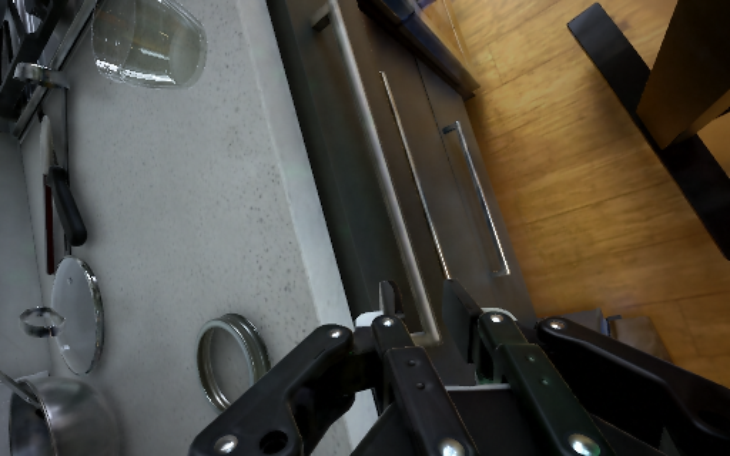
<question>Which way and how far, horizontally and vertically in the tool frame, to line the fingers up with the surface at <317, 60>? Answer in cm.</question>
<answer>6.2 cm to the left, 14.9 cm up</answer>
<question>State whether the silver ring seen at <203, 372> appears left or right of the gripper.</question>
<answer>Left</answer>
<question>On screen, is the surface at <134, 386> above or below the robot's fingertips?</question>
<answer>Below</answer>
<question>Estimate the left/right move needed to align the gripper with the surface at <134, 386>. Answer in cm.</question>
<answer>29.7 cm to the left</answer>
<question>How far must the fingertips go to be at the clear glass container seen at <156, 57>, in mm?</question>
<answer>281 mm</answer>
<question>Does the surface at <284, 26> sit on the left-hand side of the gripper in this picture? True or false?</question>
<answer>True</answer>
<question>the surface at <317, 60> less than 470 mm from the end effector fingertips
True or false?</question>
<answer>True</answer>
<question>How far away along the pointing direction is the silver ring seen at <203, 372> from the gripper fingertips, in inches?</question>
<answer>5.3 in</answer>
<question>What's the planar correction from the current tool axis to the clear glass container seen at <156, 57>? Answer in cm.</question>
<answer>18.7 cm to the left, 13.9 cm up</answer>
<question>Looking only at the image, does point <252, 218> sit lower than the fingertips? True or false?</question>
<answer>False</answer>
